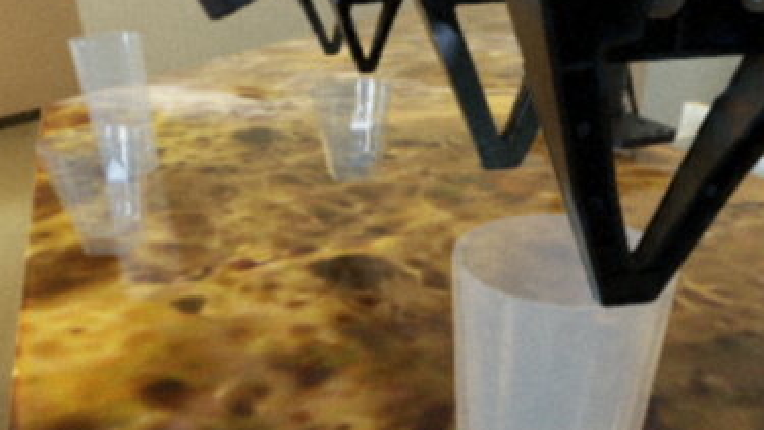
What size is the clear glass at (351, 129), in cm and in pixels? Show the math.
Real size ≈ 10.8 cm
Edges: (351, 77), (351, 182)
Size in the image = 182 - 77 = 105 px
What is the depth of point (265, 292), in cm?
48.2
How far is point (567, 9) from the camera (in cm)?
12.8
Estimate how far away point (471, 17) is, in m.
1.724
